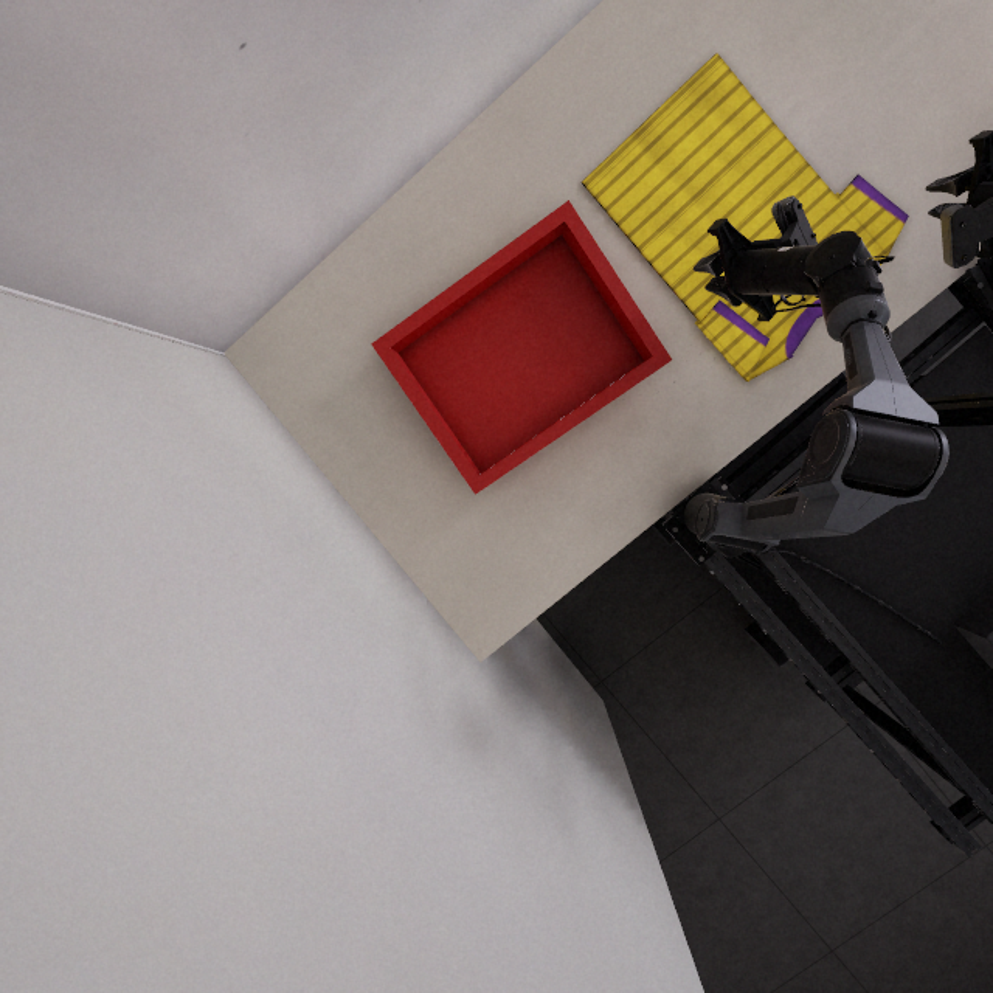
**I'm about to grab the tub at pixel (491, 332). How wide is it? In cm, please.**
37.2 cm.

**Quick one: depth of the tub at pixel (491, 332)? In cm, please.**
92.0 cm.

